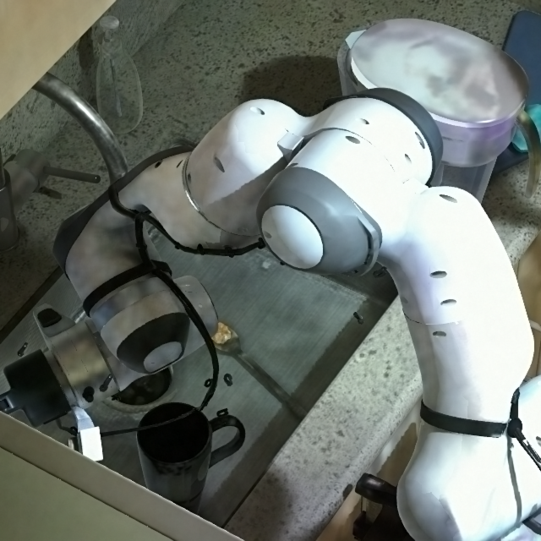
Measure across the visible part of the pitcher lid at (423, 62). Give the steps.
Physical size ≈ 23.3 cm
Opposite edges: (348, 35), (525, 100)
Apparent size = √((525 − 348)² + (100 − 35)²) = 189 px
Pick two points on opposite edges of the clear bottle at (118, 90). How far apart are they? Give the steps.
Physical size ≈ 5.8 cm
Opposite edges: (96, 94), (141, 88)
Apparent size = √((141 − 96)² + (94 − 88)²) = 45 px
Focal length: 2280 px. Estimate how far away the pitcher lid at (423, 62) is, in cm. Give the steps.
Depth = focal length × physical size ÷ apparent size = 2280 × 23.3 ÷ 189 = 281.1 cm
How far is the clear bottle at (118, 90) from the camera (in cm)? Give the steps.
Depth = focal length × physical size ÷ apparent size = 2280 × 5.8 ÷ 45 = 293.9 cm
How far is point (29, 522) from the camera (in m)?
1.020
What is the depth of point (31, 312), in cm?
285.4
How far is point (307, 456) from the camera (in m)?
2.679
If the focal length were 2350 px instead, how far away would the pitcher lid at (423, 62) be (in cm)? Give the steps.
Depth = focal length × physical size ÷ apparent size = 2350 × 23.3 ÷ 189 = 289.7 cm
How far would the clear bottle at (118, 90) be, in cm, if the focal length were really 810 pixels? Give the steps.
Depth = focal length × physical size ÷ apparent size = 810 × 5.8 ÷ 45 = 104.4 cm
